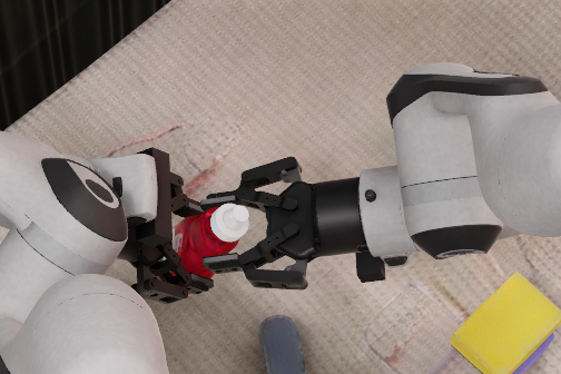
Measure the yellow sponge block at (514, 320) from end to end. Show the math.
Actual span: about 10.4 cm
Opposite edges: (472, 363), (542, 293)
Apparent span = sqrt((542 - 472)^2 + (363 - 293)^2) = 99 px
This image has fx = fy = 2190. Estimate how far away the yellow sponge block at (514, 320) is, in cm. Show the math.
Distance from the camera = focal length * actual span / apparent span = 2190 * 10.4 / 99 = 230.1 cm
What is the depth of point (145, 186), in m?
2.090
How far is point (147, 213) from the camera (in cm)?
208.4
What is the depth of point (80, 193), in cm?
198.9
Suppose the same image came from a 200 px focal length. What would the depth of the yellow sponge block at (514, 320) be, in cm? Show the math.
Distance from the camera = focal length * actual span / apparent span = 200 * 10.4 / 99 = 21.0 cm
